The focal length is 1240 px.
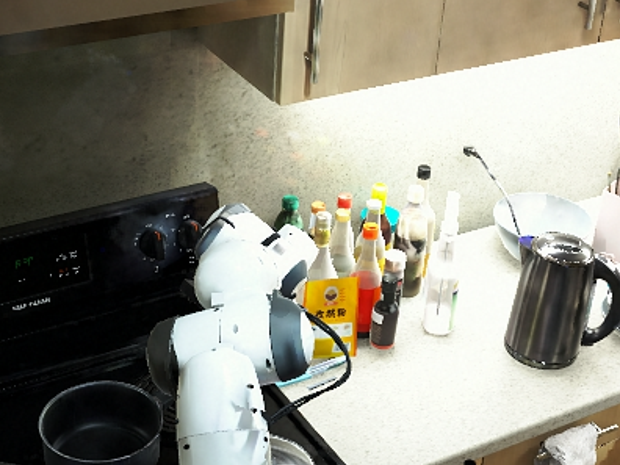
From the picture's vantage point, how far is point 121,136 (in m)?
2.241

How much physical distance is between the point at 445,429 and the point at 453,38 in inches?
27.62

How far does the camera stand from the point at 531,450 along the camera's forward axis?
236.8 centimetres

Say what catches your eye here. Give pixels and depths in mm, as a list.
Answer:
- pot (107, 451): 2042 mm
- electric kettle (551, 307): 2355 mm

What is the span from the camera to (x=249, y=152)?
2410 millimetres

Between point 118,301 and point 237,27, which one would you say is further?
point 118,301

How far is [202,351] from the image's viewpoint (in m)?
1.562

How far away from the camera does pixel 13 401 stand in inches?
85.55

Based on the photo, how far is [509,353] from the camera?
2.453m

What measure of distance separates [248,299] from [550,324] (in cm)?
93.3

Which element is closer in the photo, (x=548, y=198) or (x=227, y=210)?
(x=227, y=210)

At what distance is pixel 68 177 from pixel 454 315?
813mm

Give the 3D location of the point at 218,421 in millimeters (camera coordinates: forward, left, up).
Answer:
(1461, 107, -222)

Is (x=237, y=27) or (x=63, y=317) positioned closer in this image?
(x=237, y=27)

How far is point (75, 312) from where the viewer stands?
7.234ft

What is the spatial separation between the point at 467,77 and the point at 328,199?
15.48 inches

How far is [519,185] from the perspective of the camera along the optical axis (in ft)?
9.402

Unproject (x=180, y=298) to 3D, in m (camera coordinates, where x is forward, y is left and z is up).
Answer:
(2.325, 0.241, -0.123)
